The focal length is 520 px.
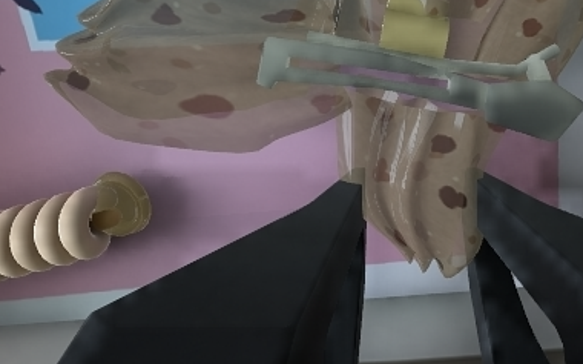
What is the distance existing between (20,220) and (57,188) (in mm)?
18

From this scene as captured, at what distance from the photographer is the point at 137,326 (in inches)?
1.87

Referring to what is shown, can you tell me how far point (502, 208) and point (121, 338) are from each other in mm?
58

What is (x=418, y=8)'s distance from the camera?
0.083 meters

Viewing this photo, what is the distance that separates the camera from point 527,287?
0.070 meters

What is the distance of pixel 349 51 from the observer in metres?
0.083

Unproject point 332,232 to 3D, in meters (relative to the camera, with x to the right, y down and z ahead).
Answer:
(0.006, 0.006, 0.069)

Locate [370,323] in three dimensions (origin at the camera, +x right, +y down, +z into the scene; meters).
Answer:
(0.023, 0.038, 0.146)

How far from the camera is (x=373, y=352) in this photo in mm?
138

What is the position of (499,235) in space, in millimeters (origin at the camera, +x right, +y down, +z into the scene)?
(35, 9, 82)

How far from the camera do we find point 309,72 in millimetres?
86

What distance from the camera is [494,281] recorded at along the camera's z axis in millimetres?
99

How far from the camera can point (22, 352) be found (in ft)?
0.531

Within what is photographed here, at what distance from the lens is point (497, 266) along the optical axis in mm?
100
